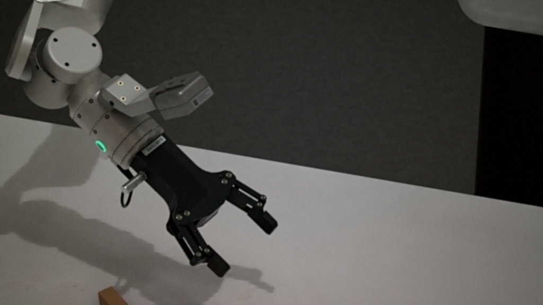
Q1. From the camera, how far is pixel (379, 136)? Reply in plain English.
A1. Depth: 3.22 m.

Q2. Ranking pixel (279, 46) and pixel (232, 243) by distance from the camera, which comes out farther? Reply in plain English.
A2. Pixel (279, 46) is further.

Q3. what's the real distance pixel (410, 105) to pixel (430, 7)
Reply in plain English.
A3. Roughly 0.35 m in a straight line.

